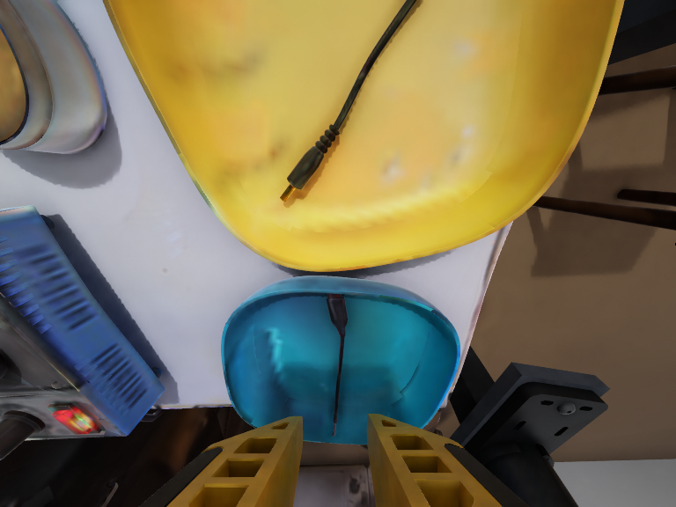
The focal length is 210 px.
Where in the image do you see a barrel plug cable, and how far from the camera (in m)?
(322,148), 0.095 m

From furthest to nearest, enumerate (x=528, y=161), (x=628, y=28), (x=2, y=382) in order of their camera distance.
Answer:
(x=628, y=28) > (x=2, y=382) > (x=528, y=161)

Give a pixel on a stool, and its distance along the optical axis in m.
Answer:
(584, 208), 0.486 m

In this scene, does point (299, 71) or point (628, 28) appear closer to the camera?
point (299, 71)

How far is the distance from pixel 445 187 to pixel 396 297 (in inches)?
2.37

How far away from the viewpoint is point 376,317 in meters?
0.145

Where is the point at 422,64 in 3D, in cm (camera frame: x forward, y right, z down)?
(8.7, 3.5, -7.7)

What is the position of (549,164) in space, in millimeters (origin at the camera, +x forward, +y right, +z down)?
(80, 79, -34)

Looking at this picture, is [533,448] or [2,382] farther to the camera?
[533,448]

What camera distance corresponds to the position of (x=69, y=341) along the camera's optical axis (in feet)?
0.396

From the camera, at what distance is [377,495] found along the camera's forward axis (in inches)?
2.96

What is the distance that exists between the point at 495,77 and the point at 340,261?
0.100 metres

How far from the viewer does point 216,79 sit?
0.088 metres

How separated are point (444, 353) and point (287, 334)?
0.106 m

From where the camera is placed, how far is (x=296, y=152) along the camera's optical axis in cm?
10.3

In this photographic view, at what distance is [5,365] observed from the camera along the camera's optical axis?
11.0cm

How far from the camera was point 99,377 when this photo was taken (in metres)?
0.133

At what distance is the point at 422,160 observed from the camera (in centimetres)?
10.4

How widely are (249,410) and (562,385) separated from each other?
25.3 centimetres
